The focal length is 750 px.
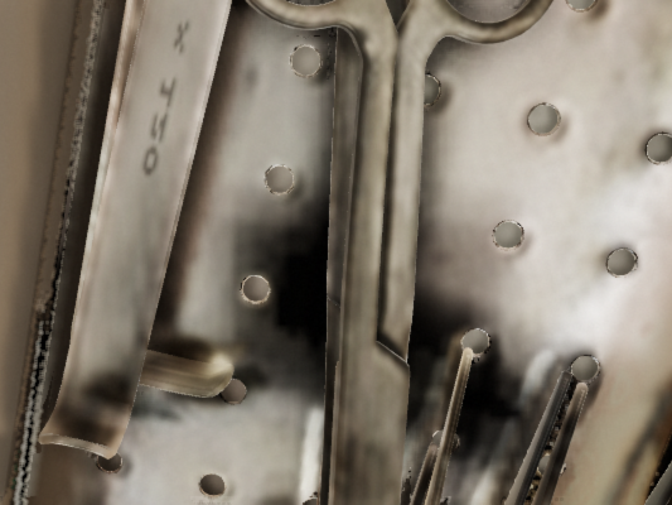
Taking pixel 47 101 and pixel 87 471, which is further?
pixel 87 471

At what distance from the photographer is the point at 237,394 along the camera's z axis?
0.461 feet

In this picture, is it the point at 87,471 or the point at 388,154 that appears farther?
the point at 87,471

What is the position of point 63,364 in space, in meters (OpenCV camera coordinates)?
(-0.050, 0.020, 0.137)

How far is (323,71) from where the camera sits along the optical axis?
0.122m

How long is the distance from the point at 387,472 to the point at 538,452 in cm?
2.8

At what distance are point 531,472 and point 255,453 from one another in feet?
0.163

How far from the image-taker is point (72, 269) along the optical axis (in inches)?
5.21

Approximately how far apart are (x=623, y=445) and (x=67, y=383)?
97mm

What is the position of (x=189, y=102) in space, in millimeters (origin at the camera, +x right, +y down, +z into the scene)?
(-22, -22, 111)

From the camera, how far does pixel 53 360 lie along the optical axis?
13.7cm

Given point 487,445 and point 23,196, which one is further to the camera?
point 487,445

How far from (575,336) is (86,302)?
82 mm

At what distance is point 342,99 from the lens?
0.116m

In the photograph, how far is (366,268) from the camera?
0.113 m

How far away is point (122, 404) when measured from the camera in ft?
0.405

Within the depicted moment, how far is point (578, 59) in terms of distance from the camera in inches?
4.71
